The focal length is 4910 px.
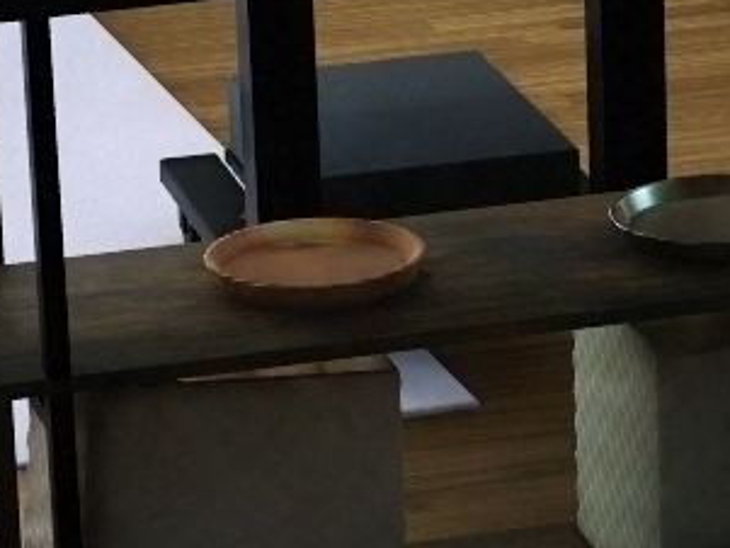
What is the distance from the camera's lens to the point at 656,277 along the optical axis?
13.980ft

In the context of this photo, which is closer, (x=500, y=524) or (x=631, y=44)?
(x=500, y=524)

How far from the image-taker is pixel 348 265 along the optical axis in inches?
169.37

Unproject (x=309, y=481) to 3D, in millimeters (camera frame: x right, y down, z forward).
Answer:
(-48, 178, 4200)

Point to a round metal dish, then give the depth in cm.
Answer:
(719, 207), 441.7 cm

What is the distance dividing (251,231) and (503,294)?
25.8cm

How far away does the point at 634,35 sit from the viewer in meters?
5.186

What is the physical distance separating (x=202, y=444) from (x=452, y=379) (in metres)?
1.082

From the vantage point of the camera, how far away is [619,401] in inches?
172.40

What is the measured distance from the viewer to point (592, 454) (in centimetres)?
448.5

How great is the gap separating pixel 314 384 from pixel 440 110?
1317mm

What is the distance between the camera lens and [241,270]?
4301 mm

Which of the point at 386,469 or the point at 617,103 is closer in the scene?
the point at 386,469

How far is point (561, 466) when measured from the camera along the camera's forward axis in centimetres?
499.1

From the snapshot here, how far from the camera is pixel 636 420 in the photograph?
170.40 inches

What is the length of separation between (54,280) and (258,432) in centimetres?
24.4

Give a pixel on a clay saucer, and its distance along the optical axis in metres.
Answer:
(306, 248), 4.352 metres

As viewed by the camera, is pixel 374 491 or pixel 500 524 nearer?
pixel 374 491

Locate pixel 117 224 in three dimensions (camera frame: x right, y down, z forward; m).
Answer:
(-0.291, -0.059, 5.775)
